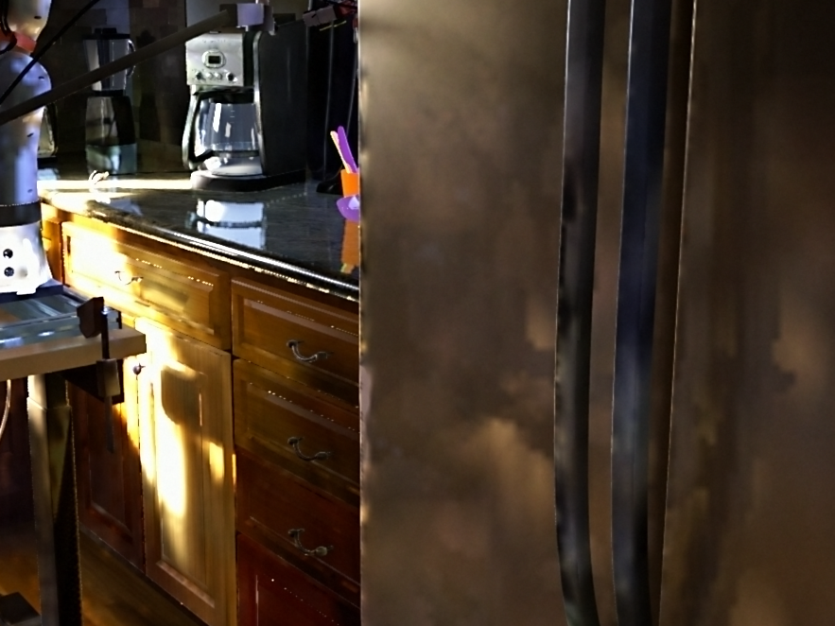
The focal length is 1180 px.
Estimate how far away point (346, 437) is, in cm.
180.6
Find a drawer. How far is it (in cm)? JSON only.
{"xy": [269, 328], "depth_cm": 194.4}
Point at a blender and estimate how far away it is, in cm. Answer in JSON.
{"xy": [116, 120], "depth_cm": 339.5}
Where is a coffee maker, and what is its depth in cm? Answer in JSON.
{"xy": [234, 112], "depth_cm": 252.1}
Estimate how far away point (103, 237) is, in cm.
242.1
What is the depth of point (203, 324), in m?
2.141
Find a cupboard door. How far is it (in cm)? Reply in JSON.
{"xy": [194, 401], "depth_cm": 219.3}
